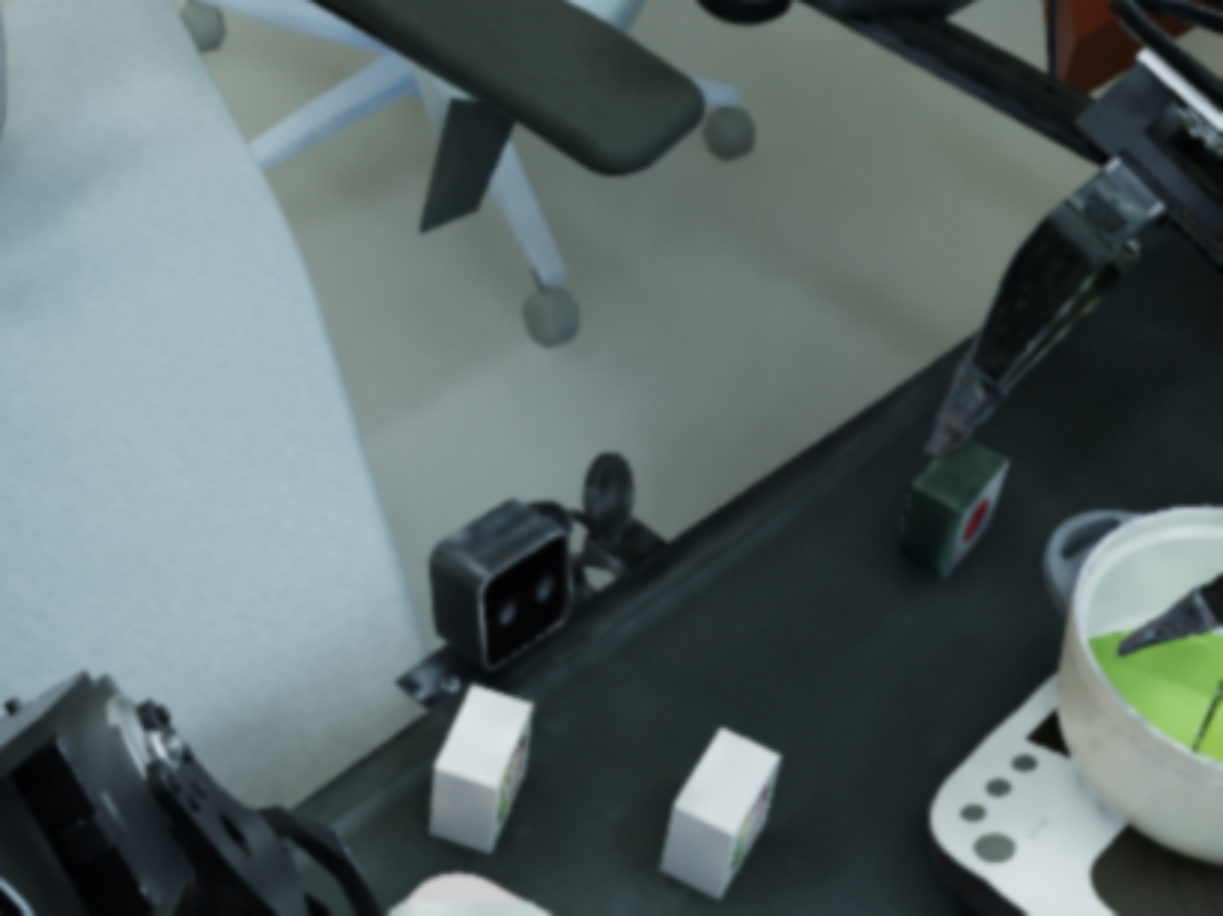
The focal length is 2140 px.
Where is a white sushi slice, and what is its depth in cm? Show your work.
Location: (484, 741)
Endpoints: (456, 840), (504, 695)
Apparent size = √((504 - 456)² + (840 - 695)²) = 153 px
Actual size ≈ 5.0 cm
Depth = focal length × actual size / apparent size = 2140 × 5.0 / 153 = 69.9 cm
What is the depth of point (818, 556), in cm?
81.7
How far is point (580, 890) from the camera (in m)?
0.701
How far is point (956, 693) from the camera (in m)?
0.771
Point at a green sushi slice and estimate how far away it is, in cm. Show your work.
Location: (973, 484)
Endpoints: (920, 566), (981, 444)
Apparent size = √((981 - 920)² + (566 - 444)²) = 136 px
Actual size ≈ 5.1 cm
Depth = focal length × actual size / apparent size = 2140 × 5.1 / 136 = 80.2 cm
